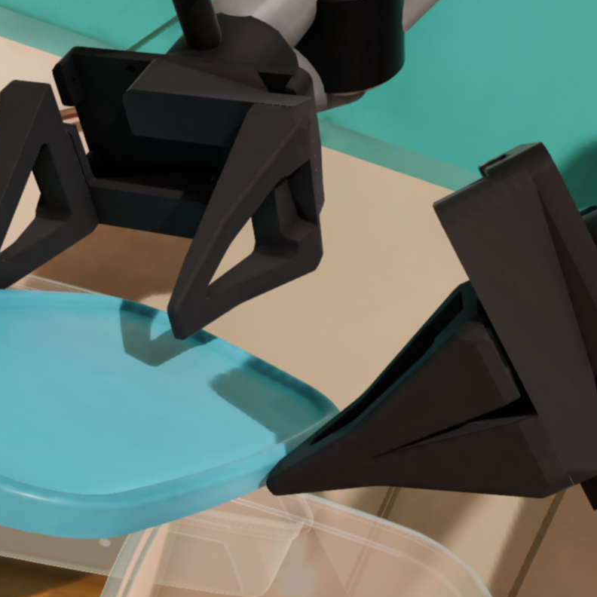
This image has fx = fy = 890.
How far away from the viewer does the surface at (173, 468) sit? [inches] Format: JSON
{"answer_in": 8.8}
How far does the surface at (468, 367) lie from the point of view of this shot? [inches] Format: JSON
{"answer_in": 7.9}
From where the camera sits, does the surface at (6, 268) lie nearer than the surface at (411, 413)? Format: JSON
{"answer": false}
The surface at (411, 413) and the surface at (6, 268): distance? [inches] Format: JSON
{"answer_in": 6.6}
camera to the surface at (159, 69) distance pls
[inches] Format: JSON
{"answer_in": 12.6}
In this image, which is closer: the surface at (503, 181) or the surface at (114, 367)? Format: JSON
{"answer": "surface at (503, 181)"}
